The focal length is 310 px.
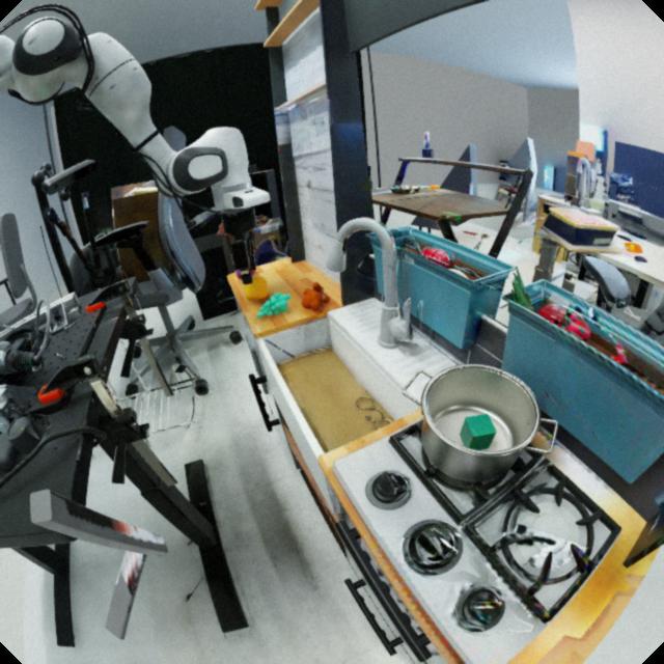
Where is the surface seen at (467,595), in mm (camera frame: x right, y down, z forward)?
(119, 231, 188)

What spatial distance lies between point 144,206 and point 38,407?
110.6cm

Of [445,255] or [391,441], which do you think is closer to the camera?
[391,441]

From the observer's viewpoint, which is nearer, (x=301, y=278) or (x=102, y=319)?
(x=102, y=319)

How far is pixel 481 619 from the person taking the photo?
6.23 inches

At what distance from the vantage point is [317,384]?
616 mm

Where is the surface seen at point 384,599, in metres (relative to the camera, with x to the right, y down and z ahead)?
(0.056, 0.287, 0.247)

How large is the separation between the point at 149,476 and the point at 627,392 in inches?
29.62

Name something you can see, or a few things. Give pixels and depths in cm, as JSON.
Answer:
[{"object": "steel pot", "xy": [460, 462], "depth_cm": 25.5}, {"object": "green block", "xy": [483, 435], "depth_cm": 28.4}, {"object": "stove knob", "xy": [482, 612], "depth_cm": 16.3}]

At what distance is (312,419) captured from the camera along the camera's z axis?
1.762 feet

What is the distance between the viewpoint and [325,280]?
31.49 inches

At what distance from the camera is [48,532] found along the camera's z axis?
0.141 metres

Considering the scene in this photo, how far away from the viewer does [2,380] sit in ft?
0.876

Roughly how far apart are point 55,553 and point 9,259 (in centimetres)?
168.7

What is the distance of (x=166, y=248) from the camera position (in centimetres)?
107.1

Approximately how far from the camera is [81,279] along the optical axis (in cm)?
99.6

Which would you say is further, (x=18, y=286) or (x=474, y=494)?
(x=18, y=286)

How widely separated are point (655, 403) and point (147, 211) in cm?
153.0
